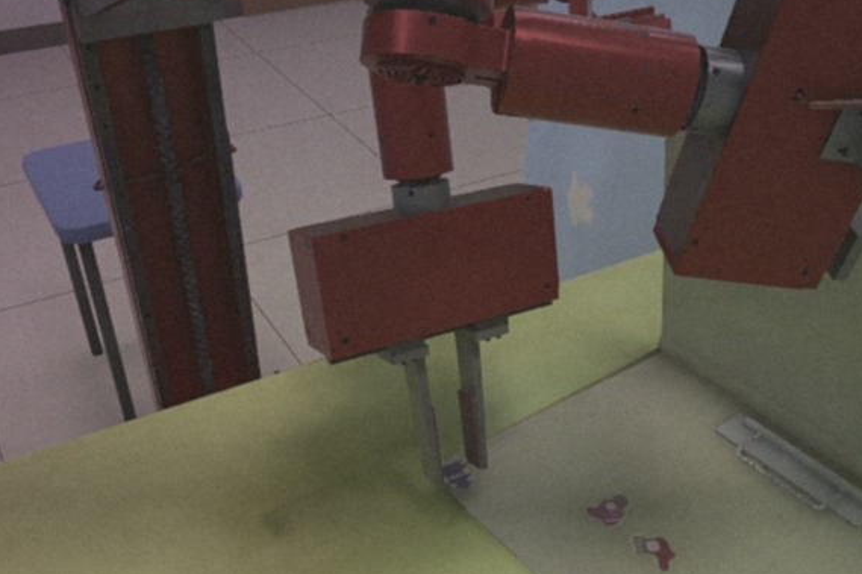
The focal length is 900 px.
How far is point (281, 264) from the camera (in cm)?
220.1
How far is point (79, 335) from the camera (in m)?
1.967
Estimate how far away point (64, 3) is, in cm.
82.3
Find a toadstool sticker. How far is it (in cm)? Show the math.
Position in the image: (658, 545)
Endpoints: (630, 535), (670, 559)
Size in pixels = √((670 − 630)² + (559 − 535)²) = 47 px
Actual size ≈ 3.1 cm
Distance from the camera = focal length × actual size ÷ size in pixels = 900 × 3.1 ÷ 47 = 59.4 cm
